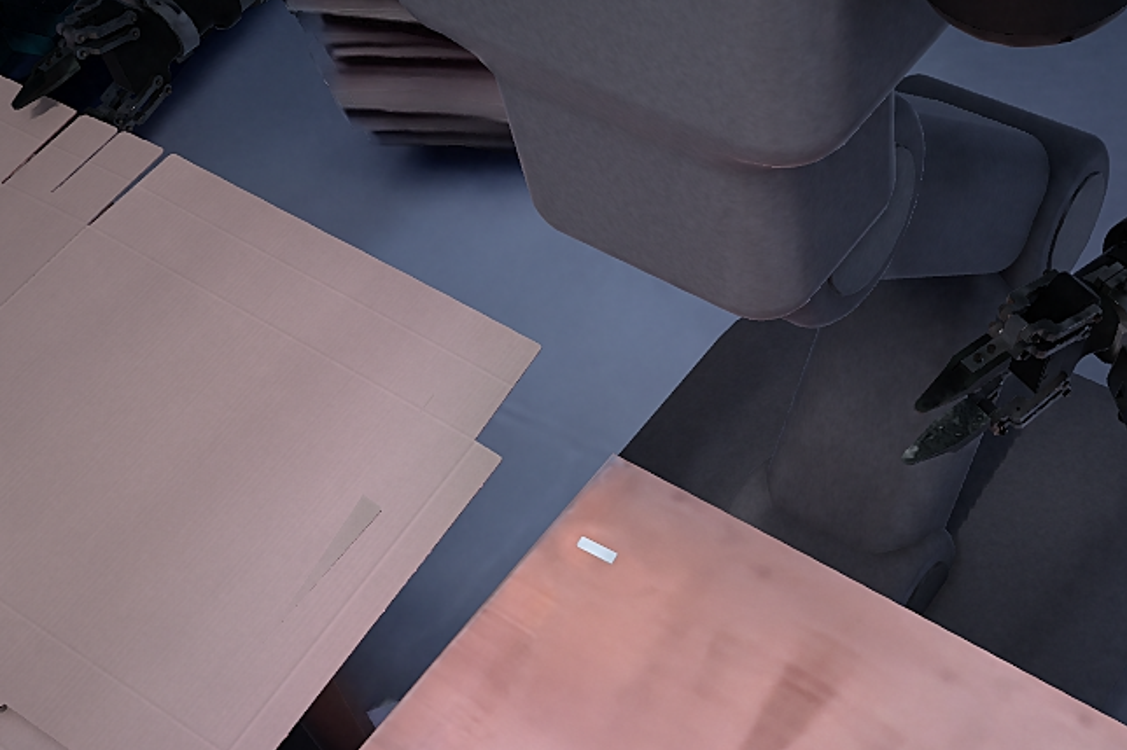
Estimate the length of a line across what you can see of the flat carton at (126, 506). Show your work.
Real size ≈ 39.9 cm
Edges: (19, 714), (281, 210)
Apparent size = √((281 − 19)² + (714 − 210)²) = 568 px
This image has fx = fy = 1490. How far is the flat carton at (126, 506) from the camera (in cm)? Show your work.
Distance from the camera = focal length × real size / apparent size = 1490 × 39.9 / 568 = 104.7 cm
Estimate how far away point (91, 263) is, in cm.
108.2
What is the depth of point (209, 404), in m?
1.01
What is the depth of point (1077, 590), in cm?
140.7
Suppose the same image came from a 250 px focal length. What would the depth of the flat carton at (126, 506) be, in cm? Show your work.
Distance from the camera = focal length × real size / apparent size = 250 × 39.9 / 568 = 17.6 cm
